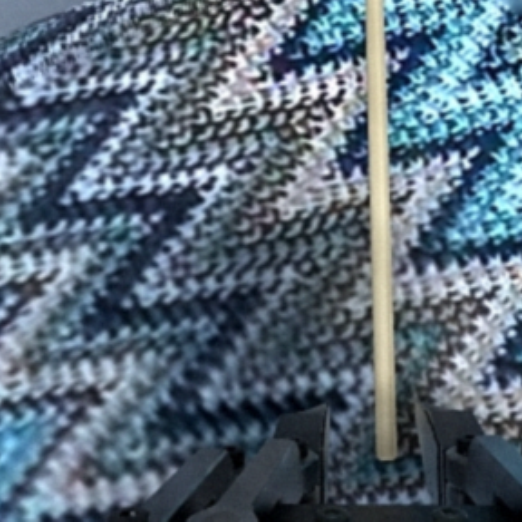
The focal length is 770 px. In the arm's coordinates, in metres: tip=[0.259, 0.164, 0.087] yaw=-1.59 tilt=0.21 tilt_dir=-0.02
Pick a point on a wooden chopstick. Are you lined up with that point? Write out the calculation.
Wooden chopstick: at (383, 209)
Where the gripper would land: (371, 406)
Gap right in the picture ≈ 0.005 m
Gap up in the picture ≈ 0.060 m
Picture right, in the arm's axes = (cos(yaw), sin(yaw)) = (cos(-1.59), sin(-1.59)) = (-0.019, -1.000)
Picture up, in the arm's axes = (-sin(yaw), cos(yaw)) = (1.000, -0.019)
Move = gap right · picture right + gap up · picture up = 0.005 · (-0.019, -1.000) + 0.060 · (1.000, -0.019) = (0.060, -0.006) m
Target = tip + move = (0.259, 0.164) + (0.060, -0.006) = (0.319, 0.158) m
Distance to move = √(0.060² + (-0.006)²) = 0.060 m
Lined up (within 0.02 m)? 0.060 ≥ 0.02, so no
